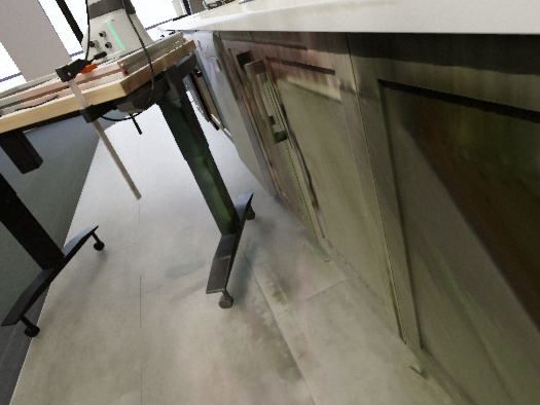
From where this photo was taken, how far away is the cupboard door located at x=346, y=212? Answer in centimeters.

That's 87.7 centimeters.

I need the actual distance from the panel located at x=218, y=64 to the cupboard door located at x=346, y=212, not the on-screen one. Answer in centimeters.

It comes to 90.0 centimeters.

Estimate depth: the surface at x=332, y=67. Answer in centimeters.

The camera is 59.3 centimeters from the surface at x=332, y=67.

